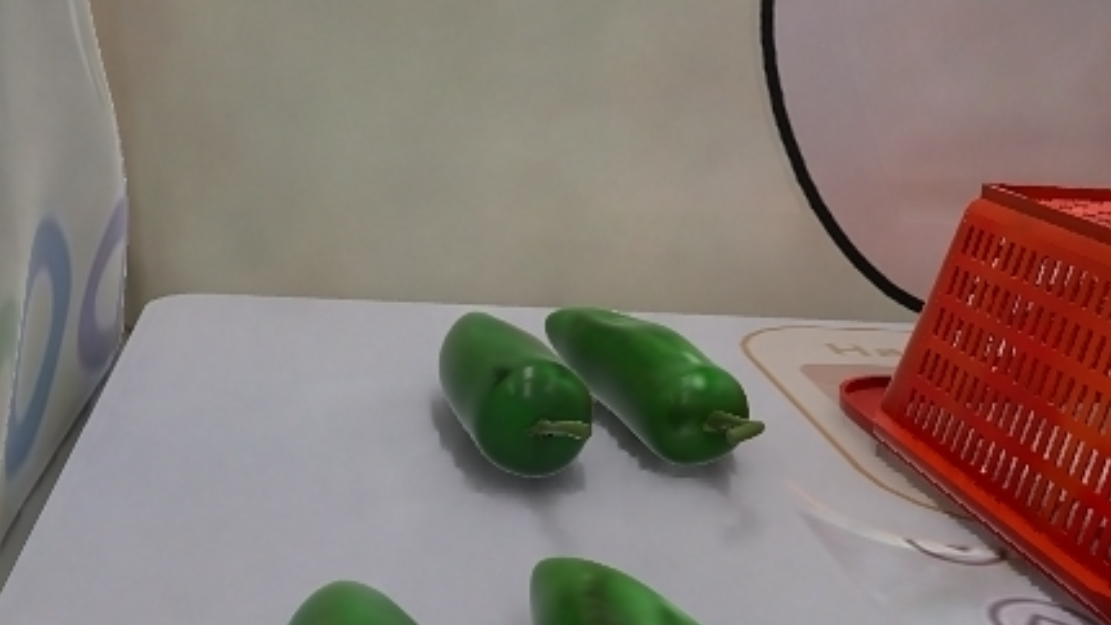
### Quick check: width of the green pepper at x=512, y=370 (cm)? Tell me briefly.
Maybe 4.1 cm.

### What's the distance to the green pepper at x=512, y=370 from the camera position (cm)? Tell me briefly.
Its depth is about 43.7 cm.

